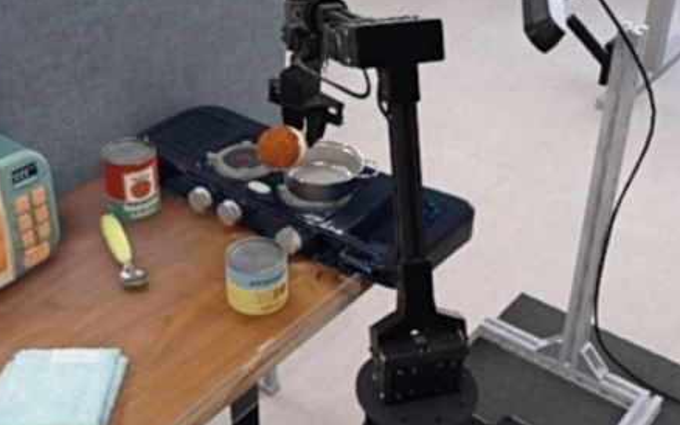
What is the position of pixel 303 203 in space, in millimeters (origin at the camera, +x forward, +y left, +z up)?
(1094, 43, 11)

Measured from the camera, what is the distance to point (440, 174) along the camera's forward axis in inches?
99.46

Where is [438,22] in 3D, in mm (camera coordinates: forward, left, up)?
(700, -75, 145)

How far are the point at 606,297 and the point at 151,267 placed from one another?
132.7cm

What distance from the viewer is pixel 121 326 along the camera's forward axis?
0.983m

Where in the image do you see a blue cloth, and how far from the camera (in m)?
(50, 377), 0.899 m

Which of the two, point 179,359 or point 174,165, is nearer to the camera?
point 179,359

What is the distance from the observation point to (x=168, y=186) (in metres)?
1.193

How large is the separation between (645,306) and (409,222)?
1502 millimetres

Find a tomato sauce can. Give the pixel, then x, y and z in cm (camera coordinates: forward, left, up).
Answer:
(137, 172), at (110.2, 24.2, 4.8)

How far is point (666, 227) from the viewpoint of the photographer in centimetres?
233.8

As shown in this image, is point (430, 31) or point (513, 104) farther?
point (513, 104)

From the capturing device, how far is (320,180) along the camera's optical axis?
1.124 m

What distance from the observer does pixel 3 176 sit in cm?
97.1

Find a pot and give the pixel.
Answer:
[319, 176]

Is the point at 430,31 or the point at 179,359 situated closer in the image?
the point at 430,31

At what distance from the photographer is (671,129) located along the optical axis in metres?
2.754

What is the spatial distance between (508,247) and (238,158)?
1.218 metres

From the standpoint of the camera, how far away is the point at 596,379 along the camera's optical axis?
96.3 cm

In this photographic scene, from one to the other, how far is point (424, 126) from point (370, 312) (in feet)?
2.830
